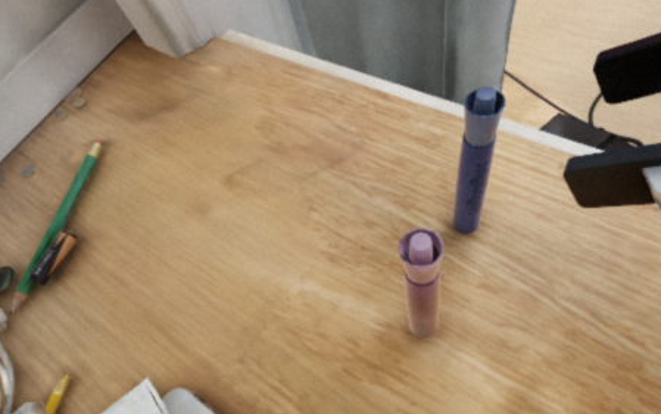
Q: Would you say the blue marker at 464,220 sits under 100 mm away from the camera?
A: No
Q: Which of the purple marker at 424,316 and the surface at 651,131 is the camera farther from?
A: The surface at 651,131
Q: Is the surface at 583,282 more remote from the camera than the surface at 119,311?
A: No
